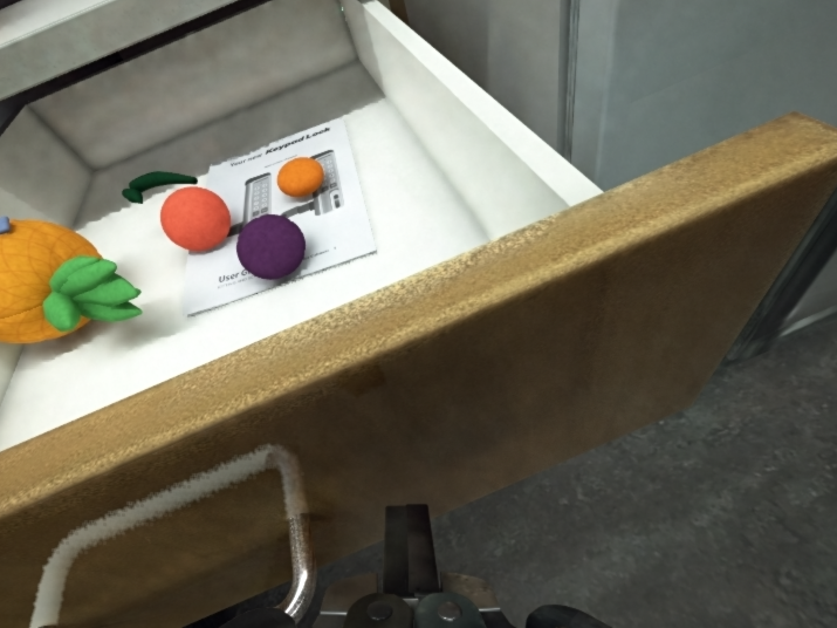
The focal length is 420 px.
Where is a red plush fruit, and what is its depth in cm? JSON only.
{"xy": [191, 227], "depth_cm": 31.8}
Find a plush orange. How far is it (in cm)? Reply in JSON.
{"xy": [309, 170], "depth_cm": 34.5}
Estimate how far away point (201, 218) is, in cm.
31.9
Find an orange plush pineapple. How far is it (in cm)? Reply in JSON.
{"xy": [57, 297], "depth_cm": 27.0}
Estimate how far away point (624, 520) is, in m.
0.75
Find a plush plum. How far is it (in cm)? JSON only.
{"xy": [269, 258], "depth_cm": 28.4}
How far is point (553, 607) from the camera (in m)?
0.07
